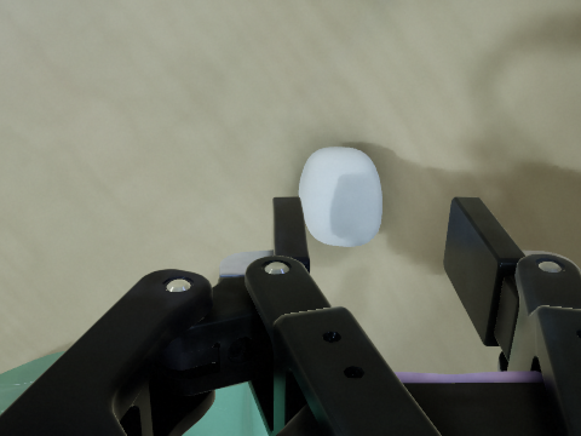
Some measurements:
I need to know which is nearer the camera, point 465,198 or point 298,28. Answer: point 465,198
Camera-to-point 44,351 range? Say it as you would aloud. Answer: two hundred forty-seven millimetres
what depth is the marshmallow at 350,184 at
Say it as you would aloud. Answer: one hundred ninety-seven millimetres
